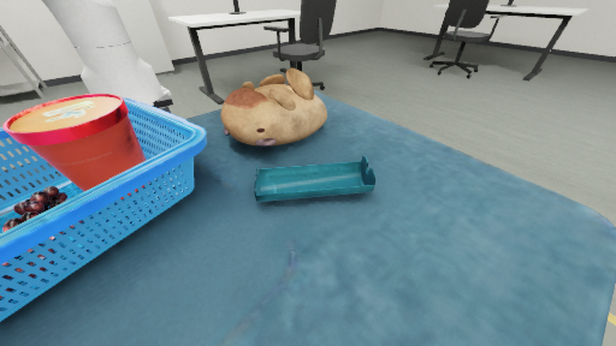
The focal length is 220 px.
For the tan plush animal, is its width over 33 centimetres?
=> No.
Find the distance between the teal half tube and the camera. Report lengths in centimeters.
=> 35.9 centimetres.
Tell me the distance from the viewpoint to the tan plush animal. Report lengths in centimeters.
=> 37.7 centimetres.
